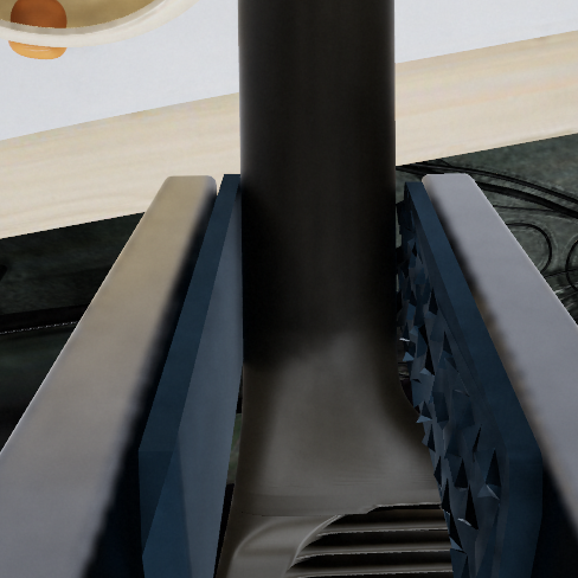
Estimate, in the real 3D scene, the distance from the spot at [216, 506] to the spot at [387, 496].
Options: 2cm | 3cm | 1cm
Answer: 3cm
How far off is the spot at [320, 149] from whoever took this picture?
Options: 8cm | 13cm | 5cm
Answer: 8cm
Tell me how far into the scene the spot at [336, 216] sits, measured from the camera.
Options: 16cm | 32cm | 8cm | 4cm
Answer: 8cm
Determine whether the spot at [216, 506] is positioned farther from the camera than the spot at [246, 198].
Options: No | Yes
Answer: No
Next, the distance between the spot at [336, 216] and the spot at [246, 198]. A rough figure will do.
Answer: 1cm
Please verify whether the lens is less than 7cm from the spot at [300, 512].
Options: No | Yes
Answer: No
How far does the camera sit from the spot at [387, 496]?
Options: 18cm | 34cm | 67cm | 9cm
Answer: 9cm
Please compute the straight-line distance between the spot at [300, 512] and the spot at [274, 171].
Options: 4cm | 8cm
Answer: 4cm
